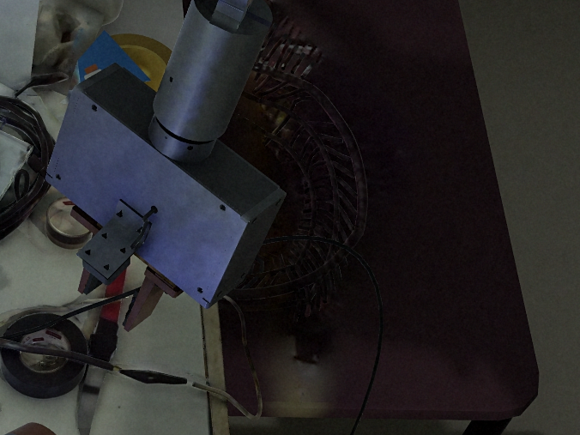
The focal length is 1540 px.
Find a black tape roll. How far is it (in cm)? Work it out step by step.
Location: (35, 386)
Endpoints: (0, 369), (78, 383)
Span in pixels = sqrt((78 - 0)^2 + (383 - 369)^2) = 79 px
Real span ≈ 6.0 cm
Distance = focal length * real span / span in pixels = 1540 * 6.0 / 79 = 117.0 cm
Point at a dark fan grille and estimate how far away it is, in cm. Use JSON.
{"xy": [356, 160], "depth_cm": 161.7}
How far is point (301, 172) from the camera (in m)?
1.668
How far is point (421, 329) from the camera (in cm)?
158.3
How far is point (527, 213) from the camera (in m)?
2.308
